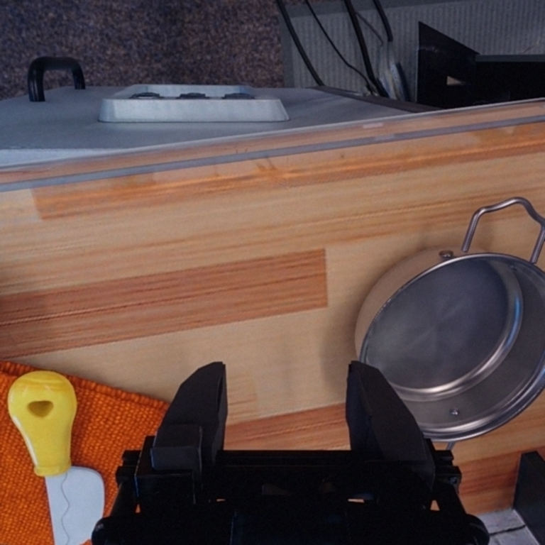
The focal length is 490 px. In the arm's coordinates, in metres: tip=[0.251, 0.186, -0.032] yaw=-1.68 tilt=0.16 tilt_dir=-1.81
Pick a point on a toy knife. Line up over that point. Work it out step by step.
Toy knife: at (47, 433)
Spot straight below the gripper: (264, 321)
Offset right in the image ≈ -0.098 m
Offset up in the image ≈ -0.036 m
Image right, in the arm's axes = (cos(yaw), sin(yaw)) = (cos(-1.68), sin(-1.68)) = (-0.109, -0.994)
Image up, in the arm's axes = (-sin(yaw), cos(yaw)) = (0.994, -0.109)
Move = offset right · image right + offset up · image up = -0.098 · (-0.109, -0.994) + (-0.036) · (0.994, -0.109) = (-0.025, 0.101) m
New position = tip + move = (0.251, 0.186) + (-0.025, 0.101) = (0.226, 0.287) m
Length of the move = √((-0.025)² + 0.101²) = 0.104 m
Lined up to begin with (within 0.02 m)? 0.104 ≥ 0.02, so no
